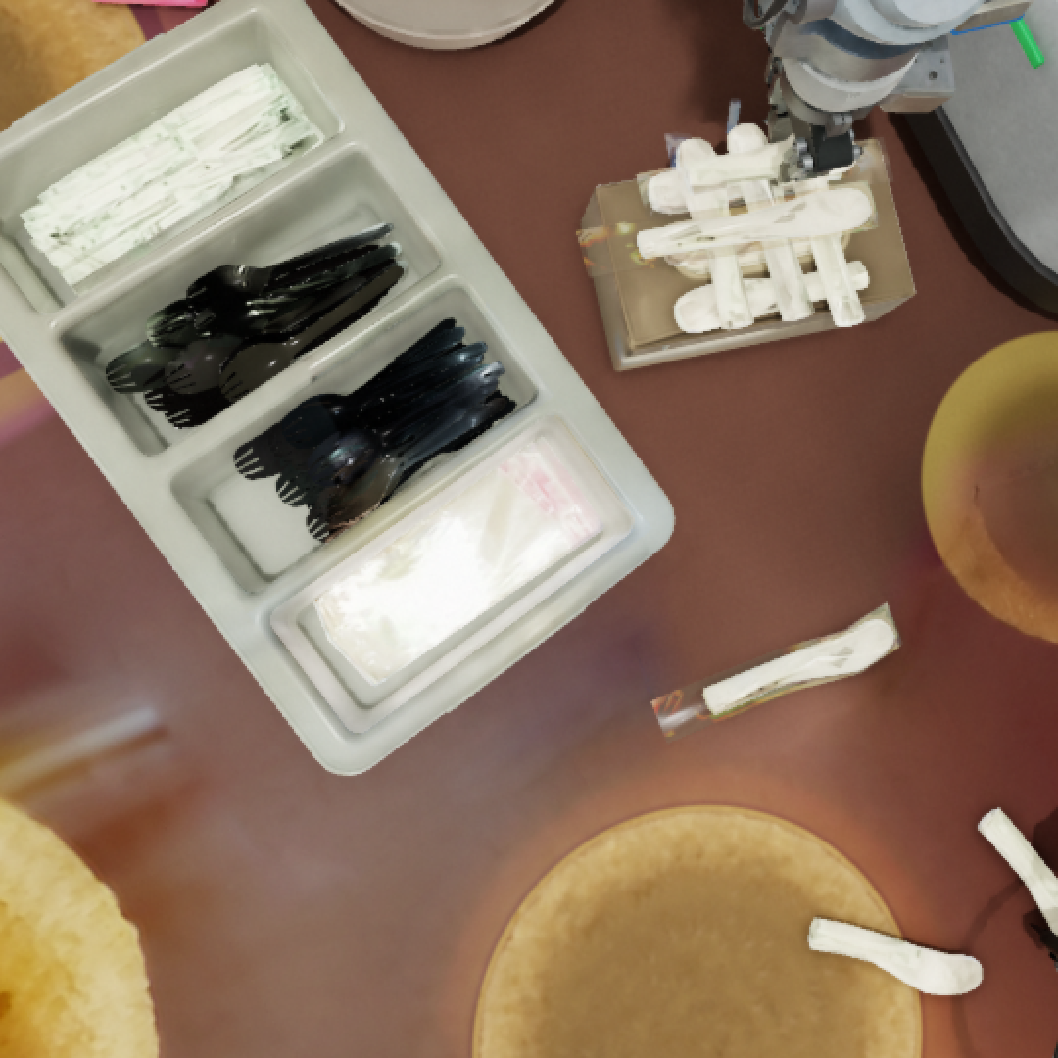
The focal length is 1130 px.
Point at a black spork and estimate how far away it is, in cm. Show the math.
Pixel: (230, 281)
Edge pixels: (186, 294), (381, 238)
Span in pixels = √((381 - 186)² + (294 - 238)²) = 203 px
True span ≈ 15.1 cm
Depth = focal length × true span / span in pixels = 1130 × 15.1 / 203 = 84.1 cm
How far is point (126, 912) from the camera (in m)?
0.839
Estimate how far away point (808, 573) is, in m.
0.939
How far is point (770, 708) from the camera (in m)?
0.924
